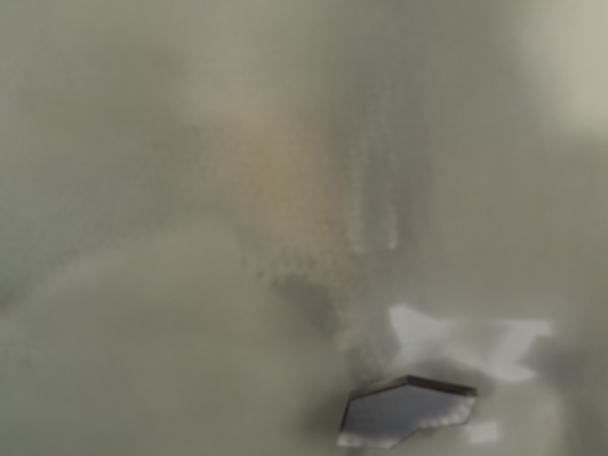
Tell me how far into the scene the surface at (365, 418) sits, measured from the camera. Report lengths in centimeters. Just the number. 9.1
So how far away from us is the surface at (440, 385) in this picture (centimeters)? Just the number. 9.0
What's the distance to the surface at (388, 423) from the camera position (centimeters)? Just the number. 9.1
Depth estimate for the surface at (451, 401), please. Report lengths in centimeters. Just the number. 8.9
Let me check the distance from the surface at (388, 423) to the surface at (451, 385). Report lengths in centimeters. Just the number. 0.9
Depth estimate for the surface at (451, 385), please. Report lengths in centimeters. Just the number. 9.1
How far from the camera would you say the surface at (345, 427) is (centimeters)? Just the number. 9.2
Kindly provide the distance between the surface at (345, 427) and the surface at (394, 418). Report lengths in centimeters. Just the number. 0.6
